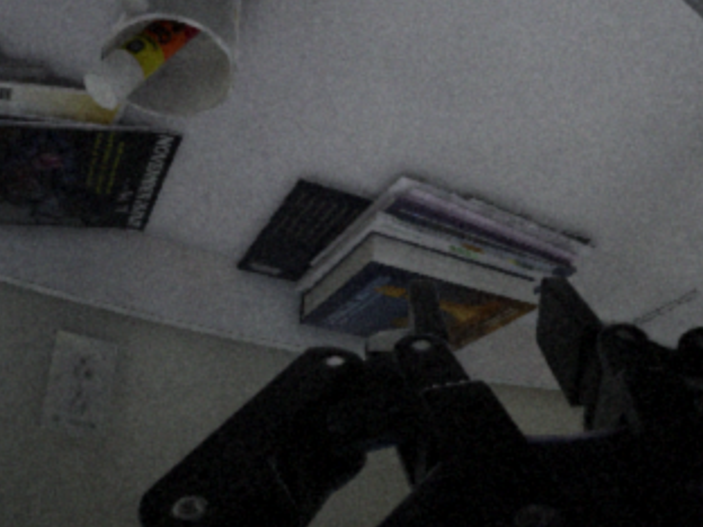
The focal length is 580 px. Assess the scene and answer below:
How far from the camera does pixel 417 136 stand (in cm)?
54.9

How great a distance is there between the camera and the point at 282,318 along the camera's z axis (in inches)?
29.67

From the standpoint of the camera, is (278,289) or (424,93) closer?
(424,93)

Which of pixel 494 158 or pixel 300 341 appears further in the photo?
pixel 300 341

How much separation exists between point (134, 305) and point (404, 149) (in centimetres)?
36.3

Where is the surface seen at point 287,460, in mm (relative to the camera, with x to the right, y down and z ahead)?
(-11, 34, 95)

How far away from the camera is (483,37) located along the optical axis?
0.441m

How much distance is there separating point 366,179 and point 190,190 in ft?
0.638

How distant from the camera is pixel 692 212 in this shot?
675 mm

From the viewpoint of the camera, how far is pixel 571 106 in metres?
0.511

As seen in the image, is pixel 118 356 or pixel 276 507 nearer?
pixel 276 507

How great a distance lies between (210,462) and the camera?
0.086 meters

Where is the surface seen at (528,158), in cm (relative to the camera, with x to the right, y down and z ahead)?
(18.5, -10.8, 58.0)

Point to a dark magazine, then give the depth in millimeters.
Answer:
(50,192), 564 millimeters

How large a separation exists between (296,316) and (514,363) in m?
0.390

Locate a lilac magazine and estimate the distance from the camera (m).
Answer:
(451, 206), 0.614 m

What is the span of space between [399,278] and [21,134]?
41.2 centimetres

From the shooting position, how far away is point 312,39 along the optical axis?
17.48 inches

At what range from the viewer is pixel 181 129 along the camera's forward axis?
0.535 m
